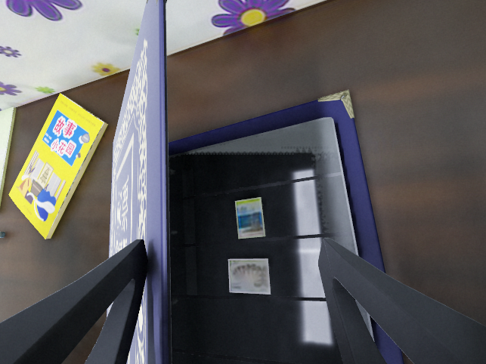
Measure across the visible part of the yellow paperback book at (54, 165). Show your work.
True span ≈ 20.7 cm
Opposite edges: (28, 219), (84, 108)
Apparent span = sqrt((84 - 28)^2 + (219 - 108)^2) = 124 px
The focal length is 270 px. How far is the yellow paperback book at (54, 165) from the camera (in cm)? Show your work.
Distance = focal length * true span / apparent span = 270 * 20.7 / 124 = 45.1 cm
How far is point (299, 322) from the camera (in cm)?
23.8
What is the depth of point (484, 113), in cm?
22.4
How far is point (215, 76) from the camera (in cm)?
35.1
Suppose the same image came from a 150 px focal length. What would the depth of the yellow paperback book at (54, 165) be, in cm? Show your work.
Distance = focal length * true span / apparent span = 150 * 20.7 / 124 = 25.0 cm
